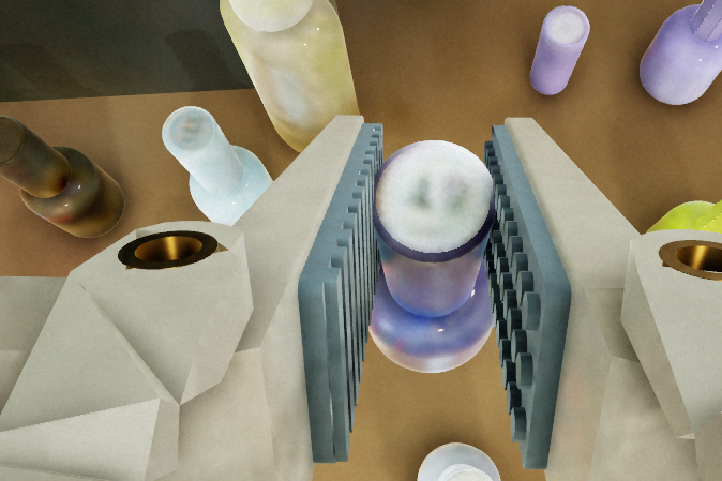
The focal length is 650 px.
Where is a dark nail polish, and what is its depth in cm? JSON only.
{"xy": [90, 218], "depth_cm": 25.2}
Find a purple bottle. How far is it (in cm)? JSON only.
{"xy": [707, 33], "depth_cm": 24.0}
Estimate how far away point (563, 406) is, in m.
0.05
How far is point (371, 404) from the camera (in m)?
0.26
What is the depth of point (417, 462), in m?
0.25
